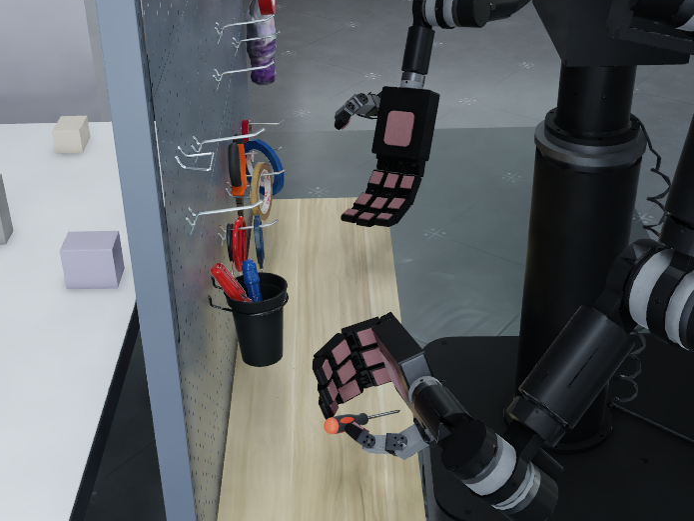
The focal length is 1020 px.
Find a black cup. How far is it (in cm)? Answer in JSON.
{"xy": [260, 336], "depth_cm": 147.0}
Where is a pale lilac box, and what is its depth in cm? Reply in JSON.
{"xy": [96, 257], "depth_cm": 173.7}
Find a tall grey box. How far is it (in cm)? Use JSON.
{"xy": [0, 227], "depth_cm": 189.2}
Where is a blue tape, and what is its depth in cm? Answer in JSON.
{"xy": [273, 157], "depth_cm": 193.4}
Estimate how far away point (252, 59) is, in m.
2.165
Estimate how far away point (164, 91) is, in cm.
109.8
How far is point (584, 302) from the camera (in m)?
1.719
